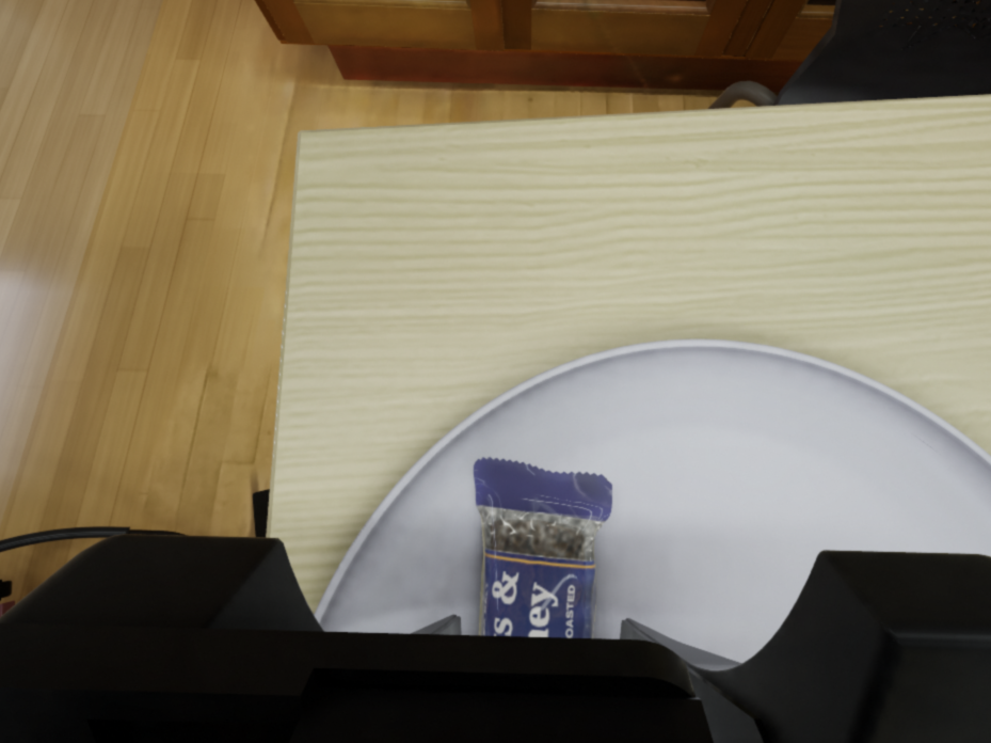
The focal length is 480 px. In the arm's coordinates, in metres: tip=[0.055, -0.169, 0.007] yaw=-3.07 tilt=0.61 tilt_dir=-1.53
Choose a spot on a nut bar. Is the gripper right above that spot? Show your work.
Nut bar: at (558, 533)
Going straight down, the gripper lands at: (540, 621)
Error right in the image ≈ 0.005 m
Error up in the image ≈ 0.028 m
Image right, in the arm's axes = (cos(yaw), sin(yaw)) = (cos(-3.07), sin(-3.07)) = (-0.997, -0.072)
Image up, in the arm's axes = (-sin(yaw), cos(yaw)) = (0.072, -0.997)
Move = error right × image right + error up × image up = 0.005 × (-0.997, -0.072) + 0.028 × (0.072, -0.997) = (-0.003, -0.028) m
Target = tip + move = (0.055, -0.169) + (-0.003, -0.028) = (0.052, -0.197) m
Distance to move = √((-0.003)² + (-0.028)²) = 0.028 m
Lined up (within 0.02 m)? 0.028 ≥ 0.02, so no
